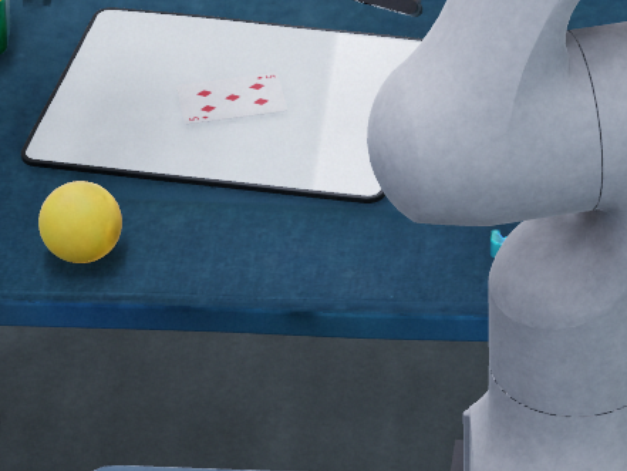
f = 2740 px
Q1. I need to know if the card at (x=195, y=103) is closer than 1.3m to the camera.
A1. no

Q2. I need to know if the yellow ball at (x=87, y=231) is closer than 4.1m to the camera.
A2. yes

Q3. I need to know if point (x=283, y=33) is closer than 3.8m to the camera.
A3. yes

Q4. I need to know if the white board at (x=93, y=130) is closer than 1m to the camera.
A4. no

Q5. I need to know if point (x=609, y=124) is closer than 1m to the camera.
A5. no

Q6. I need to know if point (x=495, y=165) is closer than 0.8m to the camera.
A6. no

